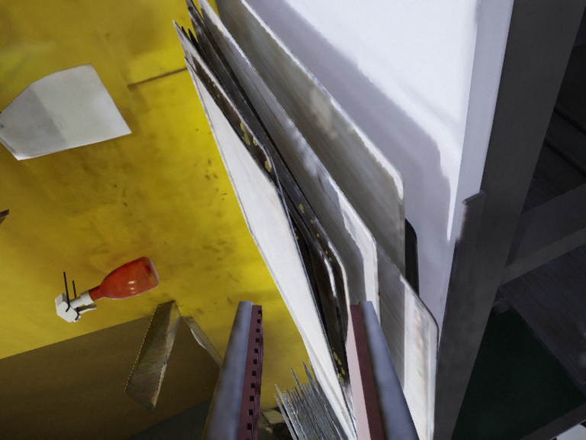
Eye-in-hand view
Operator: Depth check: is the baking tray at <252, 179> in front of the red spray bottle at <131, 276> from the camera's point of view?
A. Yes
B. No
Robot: A.
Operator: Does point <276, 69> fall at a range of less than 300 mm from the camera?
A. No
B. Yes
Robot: A.
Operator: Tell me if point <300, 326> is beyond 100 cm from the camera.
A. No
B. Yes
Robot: A.
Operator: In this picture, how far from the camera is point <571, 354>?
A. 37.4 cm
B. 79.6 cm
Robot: B.
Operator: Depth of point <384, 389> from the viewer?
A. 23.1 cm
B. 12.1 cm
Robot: B.
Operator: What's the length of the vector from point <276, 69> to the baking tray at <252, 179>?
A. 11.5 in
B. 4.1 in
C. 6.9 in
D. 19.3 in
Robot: B.
